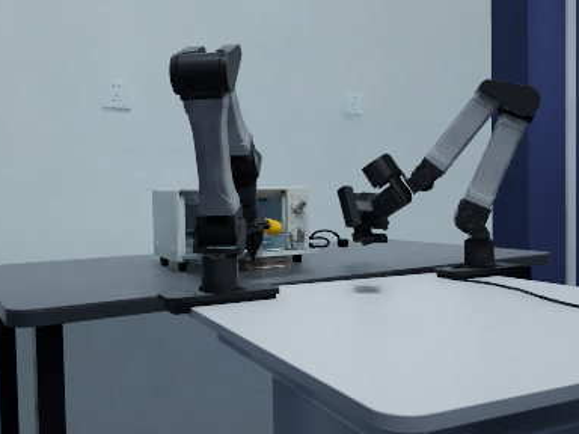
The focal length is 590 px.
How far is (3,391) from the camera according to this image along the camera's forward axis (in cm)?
160.3

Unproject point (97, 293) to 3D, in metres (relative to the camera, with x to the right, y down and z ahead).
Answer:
(-0.367, 0.145, 1.135)

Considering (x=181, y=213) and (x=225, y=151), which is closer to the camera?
(x=225, y=151)

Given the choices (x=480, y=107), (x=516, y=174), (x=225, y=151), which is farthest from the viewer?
(x=516, y=174)

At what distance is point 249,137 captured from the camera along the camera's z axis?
1.118 metres

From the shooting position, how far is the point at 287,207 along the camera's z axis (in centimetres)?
153.6

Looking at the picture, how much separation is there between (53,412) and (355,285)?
595mm

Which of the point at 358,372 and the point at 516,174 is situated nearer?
the point at 358,372

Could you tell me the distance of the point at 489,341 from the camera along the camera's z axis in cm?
68.5

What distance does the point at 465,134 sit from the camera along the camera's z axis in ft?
4.129

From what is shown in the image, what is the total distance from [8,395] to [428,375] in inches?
55.92

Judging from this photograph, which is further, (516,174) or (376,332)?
(516,174)

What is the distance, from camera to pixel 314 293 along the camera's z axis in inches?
42.67

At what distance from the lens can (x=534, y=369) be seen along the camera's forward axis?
566 millimetres

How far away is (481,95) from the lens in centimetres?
124.0

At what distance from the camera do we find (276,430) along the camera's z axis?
39.36 inches

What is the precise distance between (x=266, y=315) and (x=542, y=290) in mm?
522

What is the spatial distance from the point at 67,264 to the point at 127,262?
0.164m

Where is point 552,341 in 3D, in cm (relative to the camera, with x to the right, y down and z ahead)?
(30.1, 14.2, 67.9)

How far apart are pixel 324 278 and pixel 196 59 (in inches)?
22.71

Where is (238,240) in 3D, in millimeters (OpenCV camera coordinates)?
(-84, 39, 992)

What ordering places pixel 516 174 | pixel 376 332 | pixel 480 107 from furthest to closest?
pixel 516 174 → pixel 480 107 → pixel 376 332

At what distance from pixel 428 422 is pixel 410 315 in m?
0.398
